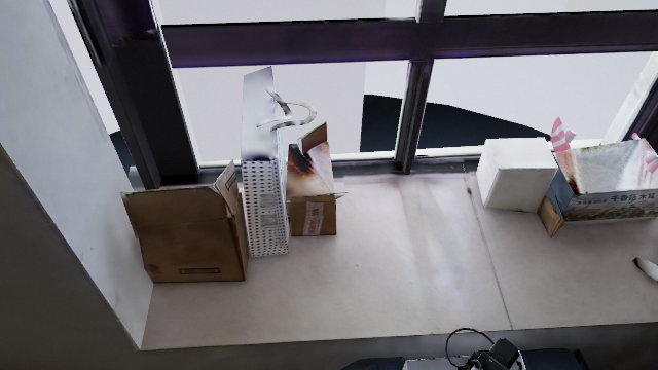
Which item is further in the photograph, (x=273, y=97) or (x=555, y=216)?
(x=555, y=216)

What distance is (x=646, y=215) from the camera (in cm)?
152.8

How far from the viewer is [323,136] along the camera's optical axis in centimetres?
151.6

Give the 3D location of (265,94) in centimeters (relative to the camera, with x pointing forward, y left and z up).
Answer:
(128.7, 15.6, 22.4)

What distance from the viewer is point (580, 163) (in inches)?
58.40

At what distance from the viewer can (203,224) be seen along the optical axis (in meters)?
1.203

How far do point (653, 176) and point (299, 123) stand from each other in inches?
39.83

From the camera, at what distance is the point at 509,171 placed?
56.85 inches

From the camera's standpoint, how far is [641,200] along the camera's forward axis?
1467 mm

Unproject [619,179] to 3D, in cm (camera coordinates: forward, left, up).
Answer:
(144.8, -80.4, 1.6)

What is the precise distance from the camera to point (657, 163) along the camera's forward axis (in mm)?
1430

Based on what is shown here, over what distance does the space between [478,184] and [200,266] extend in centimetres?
86.9

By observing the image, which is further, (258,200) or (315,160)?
(315,160)

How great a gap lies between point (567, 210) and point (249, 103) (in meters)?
0.924

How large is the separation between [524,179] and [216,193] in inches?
33.97

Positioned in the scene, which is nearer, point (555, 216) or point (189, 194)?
point (189, 194)

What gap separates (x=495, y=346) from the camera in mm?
1187

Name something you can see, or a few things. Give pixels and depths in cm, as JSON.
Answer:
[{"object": "white rectangular block", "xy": [517, 182], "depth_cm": 147.4}, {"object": "brown cardboard box", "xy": [176, 251], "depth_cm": 126.8}, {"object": "pink striped toy", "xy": [557, 137], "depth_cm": 149.8}, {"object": "white tube", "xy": [645, 263], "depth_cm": 144.3}, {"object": "dotted paper bag", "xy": [272, 232], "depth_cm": 137.8}, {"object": "small carton", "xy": [306, 212], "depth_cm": 142.3}]
